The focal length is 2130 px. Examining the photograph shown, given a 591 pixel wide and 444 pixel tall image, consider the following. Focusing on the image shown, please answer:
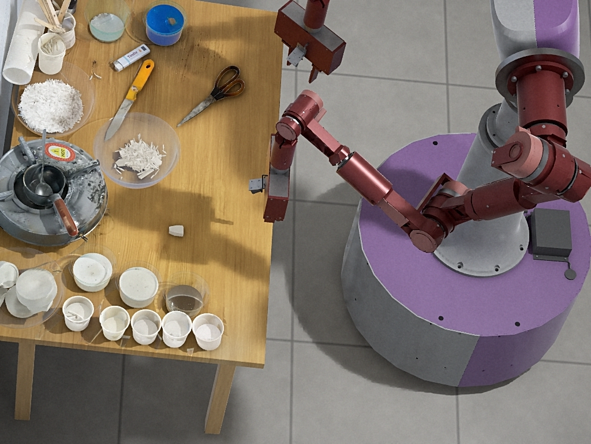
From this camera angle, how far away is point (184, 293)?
4.554 m

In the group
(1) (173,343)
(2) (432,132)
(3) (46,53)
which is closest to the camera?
(1) (173,343)

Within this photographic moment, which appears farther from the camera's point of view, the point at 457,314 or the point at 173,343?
the point at 457,314

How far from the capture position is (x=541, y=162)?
13.161ft

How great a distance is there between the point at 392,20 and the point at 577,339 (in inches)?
40.49

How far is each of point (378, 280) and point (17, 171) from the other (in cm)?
87.9

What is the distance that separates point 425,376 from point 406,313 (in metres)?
0.233

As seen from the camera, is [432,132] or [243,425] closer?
[243,425]

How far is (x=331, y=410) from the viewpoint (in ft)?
16.492

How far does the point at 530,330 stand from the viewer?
4877 millimetres

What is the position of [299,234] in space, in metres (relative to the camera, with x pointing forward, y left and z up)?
(5.271, -0.009, -0.031)

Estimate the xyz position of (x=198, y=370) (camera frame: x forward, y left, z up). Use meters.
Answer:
(5.033, 0.229, -0.351)

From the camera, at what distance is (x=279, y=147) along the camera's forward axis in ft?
14.204

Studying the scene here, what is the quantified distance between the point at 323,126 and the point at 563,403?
94.9cm

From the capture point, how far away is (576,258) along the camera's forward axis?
4.990 metres

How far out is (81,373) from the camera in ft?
16.359

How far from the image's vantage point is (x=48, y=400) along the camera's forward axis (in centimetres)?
493.8
